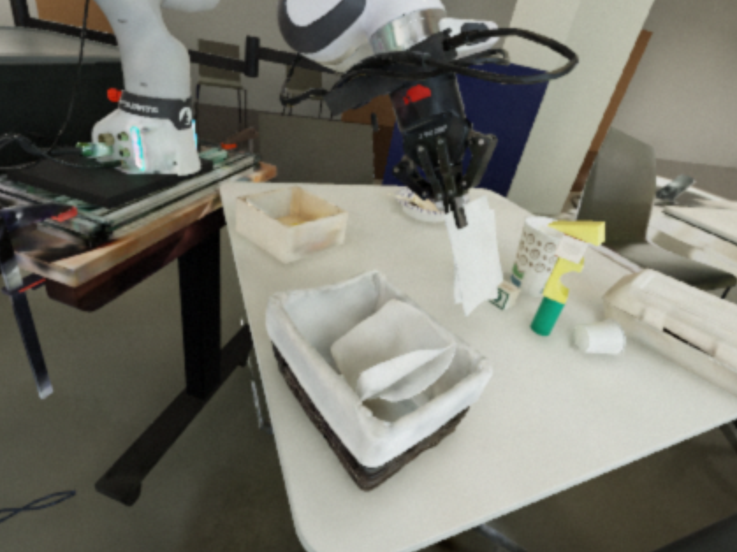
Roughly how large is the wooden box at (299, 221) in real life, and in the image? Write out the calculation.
Real size ≈ 18.2 cm
Edge pixels: (241, 234), (348, 212)
Size in the image = √((348 - 241)² + (234 - 212)²) = 109 px
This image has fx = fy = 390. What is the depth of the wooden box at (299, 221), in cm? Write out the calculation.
Distance from the camera = focal length × real size / size in the image = 390 × 18.2 / 109 = 65.1 cm
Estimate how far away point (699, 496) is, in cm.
122.0
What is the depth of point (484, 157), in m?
0.412
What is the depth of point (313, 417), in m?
0.362
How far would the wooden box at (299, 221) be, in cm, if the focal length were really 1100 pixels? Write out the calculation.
Distance from the camera = focal length × real size / size in the image = 1100 × 18.2 / 109 = 183.7 cm
